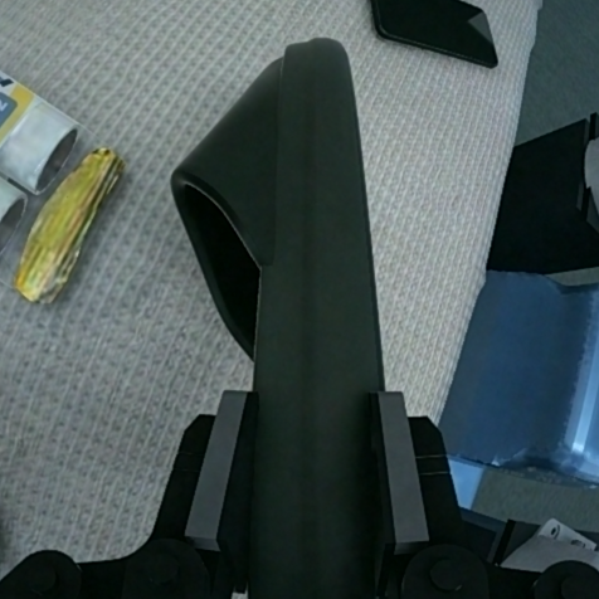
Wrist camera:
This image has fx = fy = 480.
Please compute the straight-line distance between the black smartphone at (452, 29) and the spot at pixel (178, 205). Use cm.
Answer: roughly 38 cm
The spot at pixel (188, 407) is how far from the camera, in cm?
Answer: Looks like 29 cm.
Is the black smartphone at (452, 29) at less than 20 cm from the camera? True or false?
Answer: False
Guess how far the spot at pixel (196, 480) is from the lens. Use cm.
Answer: Roughly 8 cm from the viewpoint.
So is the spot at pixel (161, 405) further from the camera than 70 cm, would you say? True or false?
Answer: False
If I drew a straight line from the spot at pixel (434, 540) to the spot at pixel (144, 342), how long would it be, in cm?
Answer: About 24 cm.
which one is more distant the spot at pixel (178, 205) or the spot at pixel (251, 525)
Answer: I'd go with the spot at pixel (178, 205).
